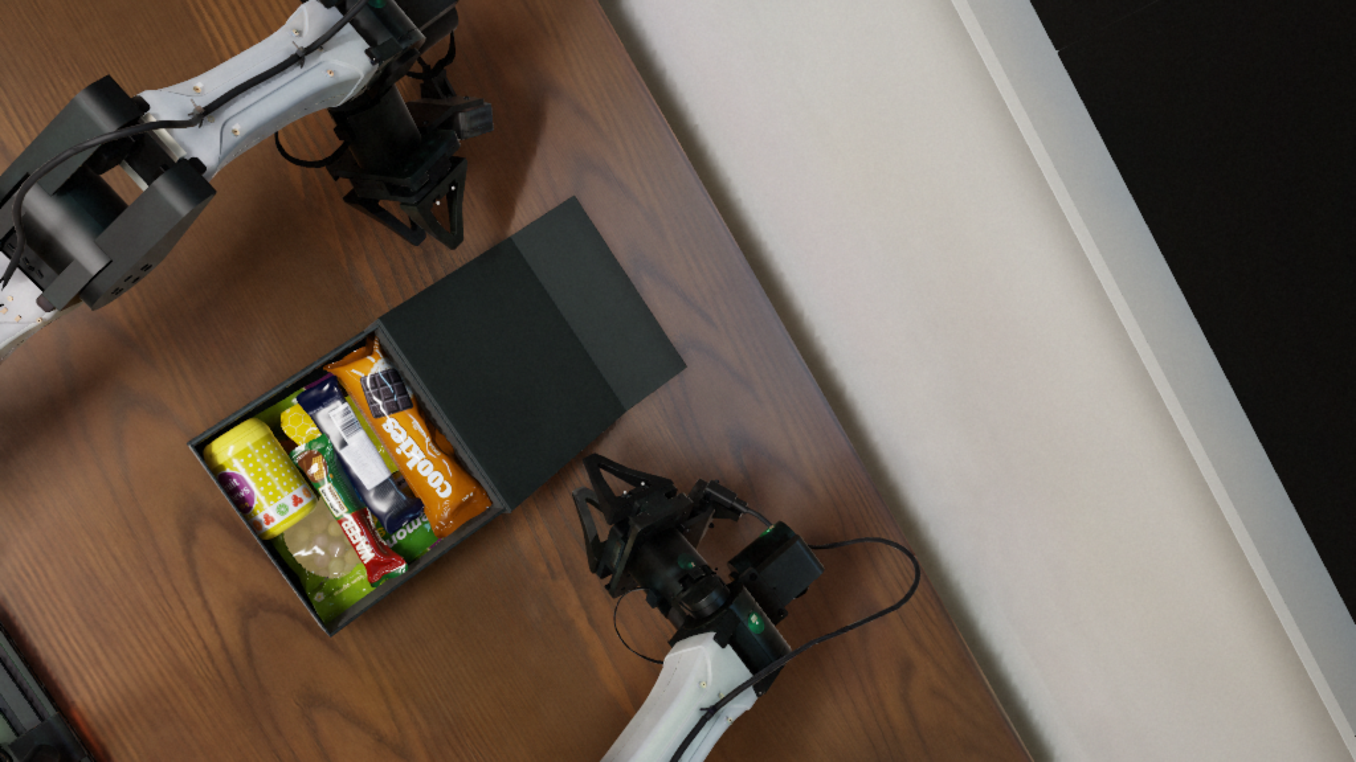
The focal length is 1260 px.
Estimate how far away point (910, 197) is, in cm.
110.9
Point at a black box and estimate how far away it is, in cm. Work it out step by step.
Location: (563, 345)
Edges: (379, 317), (509, 513)
Apparent size = √((509 - 379)² + (513 - 317)²) = 235 px
True size ≈ 20.1 cm
Depth = focal length × true size / apparent size = 1260 × 20.1 / 235 = 107.8 cm
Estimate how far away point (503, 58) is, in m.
1.210
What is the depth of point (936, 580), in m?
1.468
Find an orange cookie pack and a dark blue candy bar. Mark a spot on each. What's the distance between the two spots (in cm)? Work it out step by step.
Orange cookie pack: at (389, 392), depth ≈ 107.7 cm
Dark blue candy bar: at (333, 422), depth ≈ 106.7 cm
Gap across the image ≈ 5.3 cm
Depth gap = 107.7 - 106.7 = 1.0 cm
Distance = √(gap across the image² + depth gap²) = √(5.3² + 1.0²) = 5.4 cm
